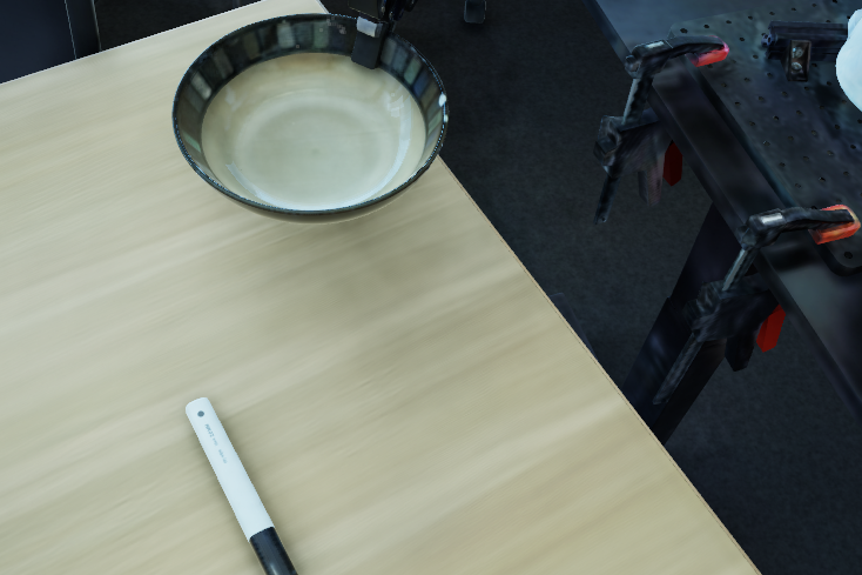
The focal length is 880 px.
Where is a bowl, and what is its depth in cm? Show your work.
Location: (273, 80)
Edge pixels: (171, 118), (448, 118)
Size in the image = 448 - 171 = 277 px
Real size ≈ 20.1 cm
Distance = focal length * real size / size in the image = 880 * 20.1 / 277 = 63.9 cm
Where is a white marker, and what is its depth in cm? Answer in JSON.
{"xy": [231, 480], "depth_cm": 57.3}
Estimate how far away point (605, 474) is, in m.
0.61
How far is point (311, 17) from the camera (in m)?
0.70
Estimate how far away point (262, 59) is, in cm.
70.0
